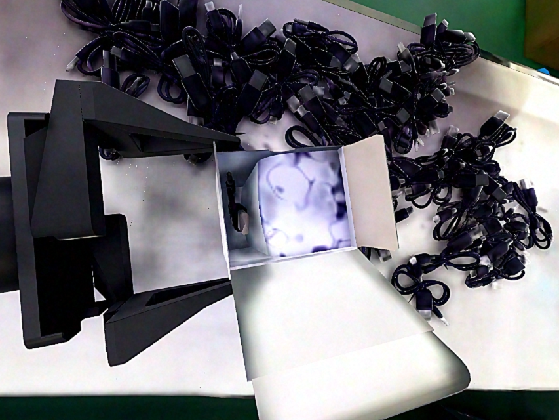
Estimate how far the black cord at (455,246) lies from pixel (462,1) in the physical scene. (in mm) Number only.
Answer:
1604
Guess how far pixel (419,239) is from the lens. (in mm) Number only.
Answer:
289
Identify whichever of the bagged gadget at (284,190) and pixel (419,229) lies farther from the camera.
Answer:
pixel (419,229)
Let me check the distance from pixel (405,370) to the bagged gadget at (284,190). (in mm) Number only.
Answer:
92
